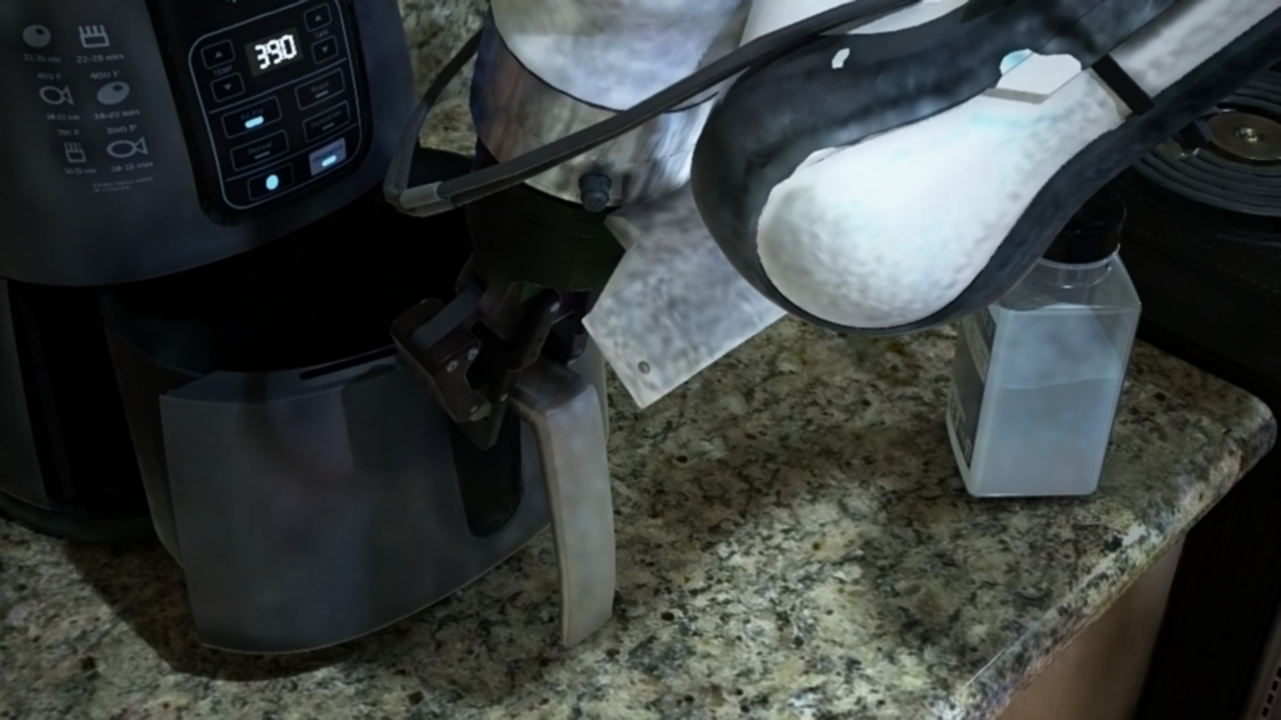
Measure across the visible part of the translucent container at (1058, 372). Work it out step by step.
Real size: about 9.5 cm
Edges: (954, 355), (1124, 383)
Apparent size = sqrt((1124 - 954)^2 + (383 - 355)^2) = 172 px
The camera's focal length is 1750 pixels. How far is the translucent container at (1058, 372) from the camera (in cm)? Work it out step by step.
Depth = focal length * real size / apparent size = 1750 * 9.5 / 172 = 96.7 cm
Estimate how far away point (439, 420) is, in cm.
76.0
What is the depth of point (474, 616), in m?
0.87
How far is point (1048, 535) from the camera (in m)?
0.93
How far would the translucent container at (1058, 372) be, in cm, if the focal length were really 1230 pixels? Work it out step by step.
Depth = focal length * real size / apparent size = 1230 * 9.5 / 172 = 67.9 cm
